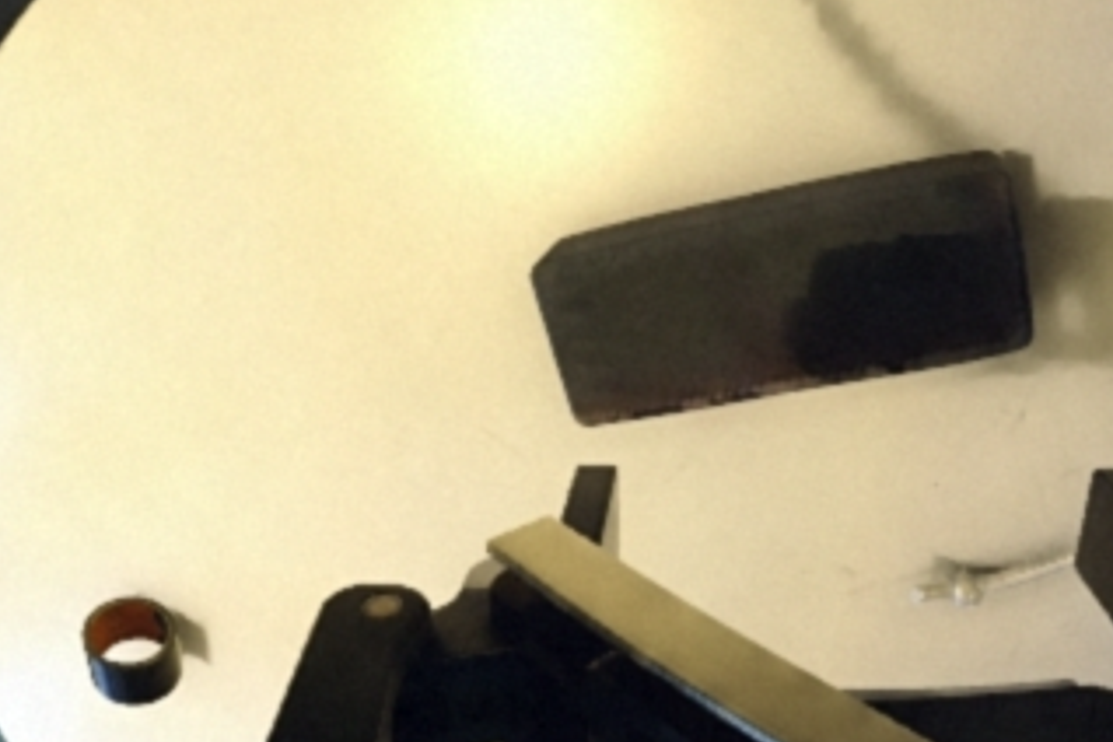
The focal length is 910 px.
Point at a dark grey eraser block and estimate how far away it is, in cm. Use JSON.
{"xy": [649, 285], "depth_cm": 22.9}
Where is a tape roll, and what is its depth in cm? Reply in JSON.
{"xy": [155, 670], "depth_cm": 33.8}
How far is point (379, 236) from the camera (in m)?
0.269
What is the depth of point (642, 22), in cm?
22.9
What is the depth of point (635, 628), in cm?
8.9
